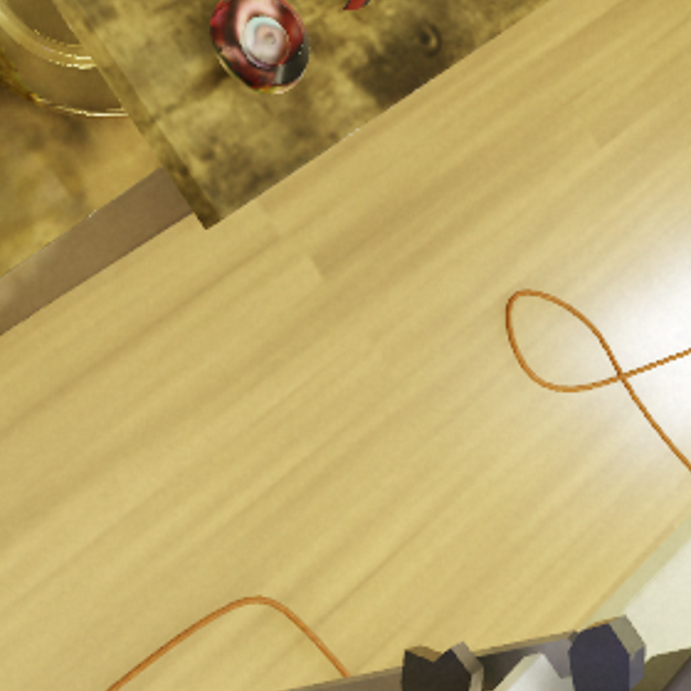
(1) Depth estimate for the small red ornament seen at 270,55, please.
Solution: The distance from the camera to the small red ornament seen at 270,55 comes out to 0.8 m.
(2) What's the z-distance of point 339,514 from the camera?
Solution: The camera is separated from point 339,514 by 1.7 m.
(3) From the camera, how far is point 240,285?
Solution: In this image, the depth of point 240,285 is roughly 1.7 m.
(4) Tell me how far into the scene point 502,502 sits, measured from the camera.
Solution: From the viewpoint of this photo, point 502,502 is 1.8 m away.
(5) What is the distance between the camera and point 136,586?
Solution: Seen from the camera, point 136,586 lies at a depth of 1.6 m.
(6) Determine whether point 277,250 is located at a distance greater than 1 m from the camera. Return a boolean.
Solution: true
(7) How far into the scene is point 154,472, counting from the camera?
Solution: From where the picture was taken, point 154,472 is about 1.6 m away.
